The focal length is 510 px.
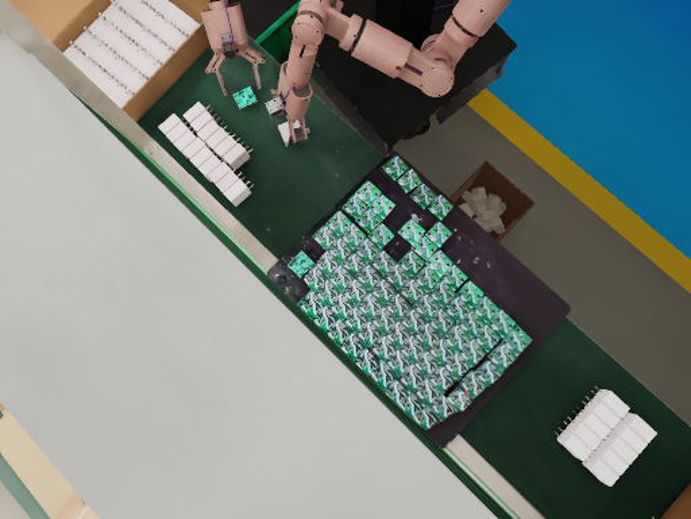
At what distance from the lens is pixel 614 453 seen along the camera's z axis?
3.418ft

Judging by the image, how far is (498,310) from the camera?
1129 millimetres

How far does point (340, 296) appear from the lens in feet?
3.772

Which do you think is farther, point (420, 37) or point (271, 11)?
point (271, 11)

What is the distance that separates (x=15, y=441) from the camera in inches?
44.87

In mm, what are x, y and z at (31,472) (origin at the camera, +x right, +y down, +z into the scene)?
(-699, 473, 1127)

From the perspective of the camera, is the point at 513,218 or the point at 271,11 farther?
the point at 271,11

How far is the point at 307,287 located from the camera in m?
1.175

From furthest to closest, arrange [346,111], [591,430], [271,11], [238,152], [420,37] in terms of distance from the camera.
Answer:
[271,11], [346,111], [420,37], [238,152], [591,430]

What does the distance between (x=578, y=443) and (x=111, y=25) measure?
4.716 ft

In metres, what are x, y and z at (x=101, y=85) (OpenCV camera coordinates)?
(-0.591, -0.420, 1.227)

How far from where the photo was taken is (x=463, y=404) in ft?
3.603

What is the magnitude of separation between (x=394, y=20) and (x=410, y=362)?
1054mm

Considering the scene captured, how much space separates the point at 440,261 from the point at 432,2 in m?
0.874

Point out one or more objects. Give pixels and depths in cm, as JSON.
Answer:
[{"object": "green pcb", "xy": [482, 310], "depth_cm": 113.0}, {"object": "black mat", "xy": [513, 289], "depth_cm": 115.3}, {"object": "green circuit board", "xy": [415, 230], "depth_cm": 116.9}]

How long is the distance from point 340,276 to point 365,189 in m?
0.212

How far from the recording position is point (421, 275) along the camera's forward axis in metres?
1.150

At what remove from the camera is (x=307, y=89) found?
1.013 meters
